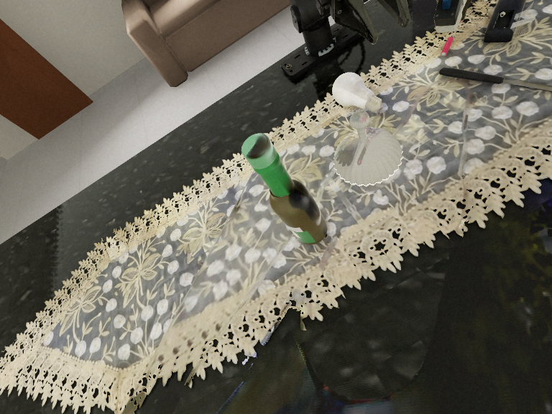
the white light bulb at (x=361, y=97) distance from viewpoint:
53 cm.
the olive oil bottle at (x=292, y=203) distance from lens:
36 cm.
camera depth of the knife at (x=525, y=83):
46 cm.
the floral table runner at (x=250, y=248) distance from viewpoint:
50 cm.
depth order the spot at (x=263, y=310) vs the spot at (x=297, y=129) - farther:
The spot at (x=297, y=129).
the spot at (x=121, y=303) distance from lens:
55 cm.
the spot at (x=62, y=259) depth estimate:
69 cm.
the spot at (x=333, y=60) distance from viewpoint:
67 cm.
